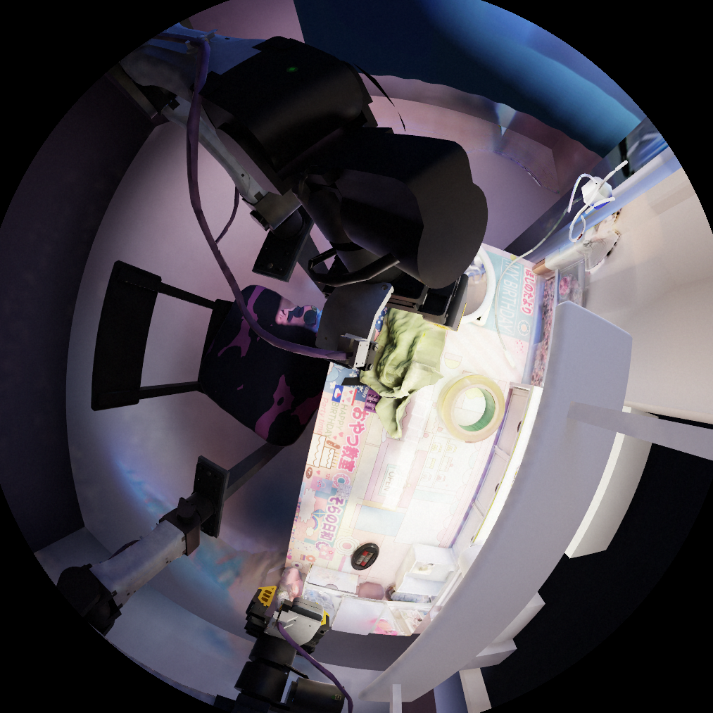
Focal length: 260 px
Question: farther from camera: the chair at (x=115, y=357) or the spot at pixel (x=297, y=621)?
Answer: The chair at (x=115, y=357).

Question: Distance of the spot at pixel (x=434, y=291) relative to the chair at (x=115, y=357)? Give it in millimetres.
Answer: 651 mm.

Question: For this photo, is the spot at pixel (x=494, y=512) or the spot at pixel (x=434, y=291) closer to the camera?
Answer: The spot at pixel (x=434, y=291).

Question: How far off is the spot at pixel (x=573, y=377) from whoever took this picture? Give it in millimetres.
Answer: 116 mm.

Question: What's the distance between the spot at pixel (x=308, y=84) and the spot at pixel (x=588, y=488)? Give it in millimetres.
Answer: 292 mm.

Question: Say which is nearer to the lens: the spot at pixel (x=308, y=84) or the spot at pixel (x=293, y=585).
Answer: The spot at pixel (x=308, y=84).

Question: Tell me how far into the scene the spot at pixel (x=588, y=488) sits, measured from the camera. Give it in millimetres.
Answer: 112 mm.

